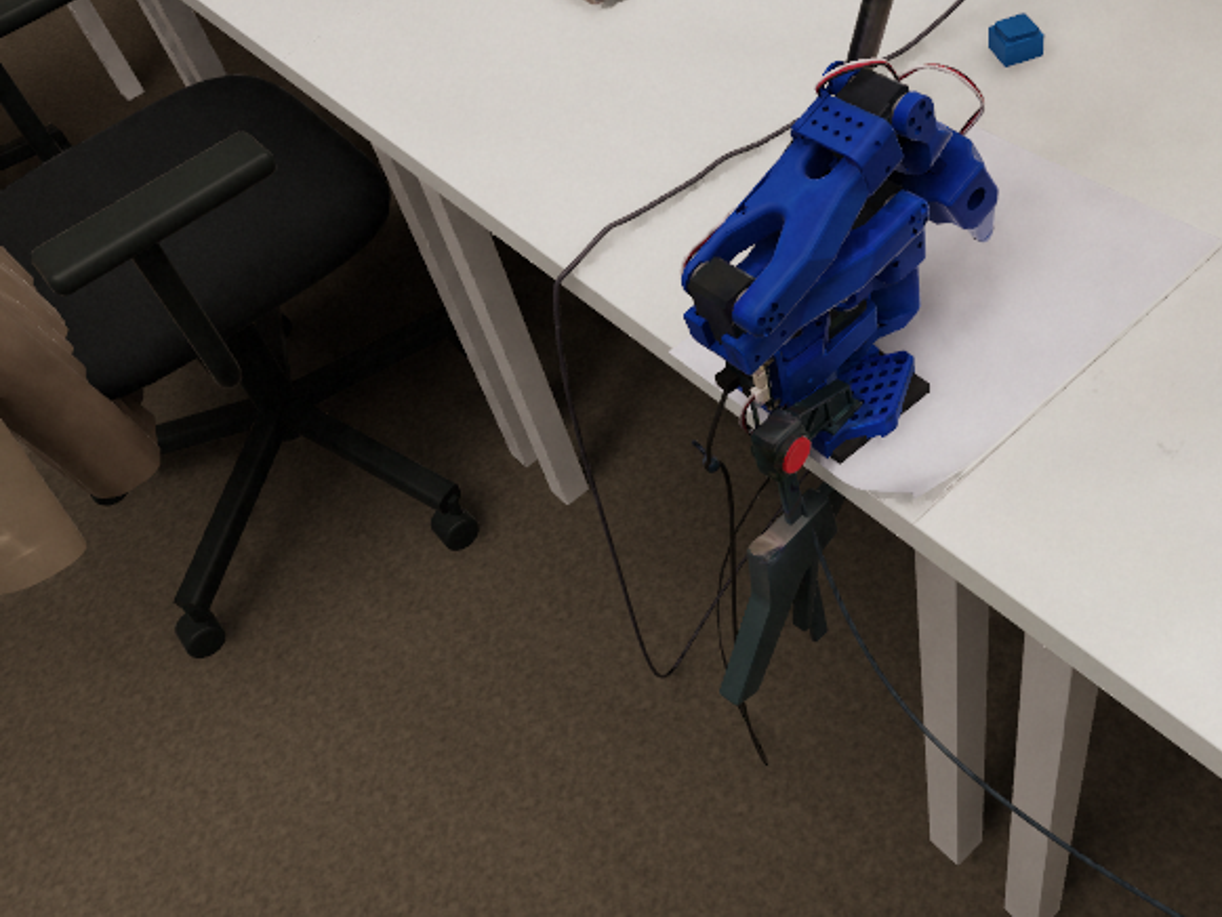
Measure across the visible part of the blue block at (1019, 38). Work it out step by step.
Physical size ~ 3.9 cm
Opposite edges: (991, 48), (1040, 31)
Apparent size = sqrt((1040 - 991)**2 + (48 - 31)**2) = 52 px
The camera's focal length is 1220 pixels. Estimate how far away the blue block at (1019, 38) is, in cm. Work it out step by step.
Depth = focal length * physical size / apparent size = 1220 * 3.9 / 52 = 91.5 cm
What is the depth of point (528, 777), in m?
1.448
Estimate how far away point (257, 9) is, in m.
1.238
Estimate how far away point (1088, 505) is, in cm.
68.7
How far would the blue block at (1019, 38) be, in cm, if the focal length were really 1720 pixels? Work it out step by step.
Depth = focal length * physical size / apparent size = 1720 * 3.9 / 52 = 129.0 cm
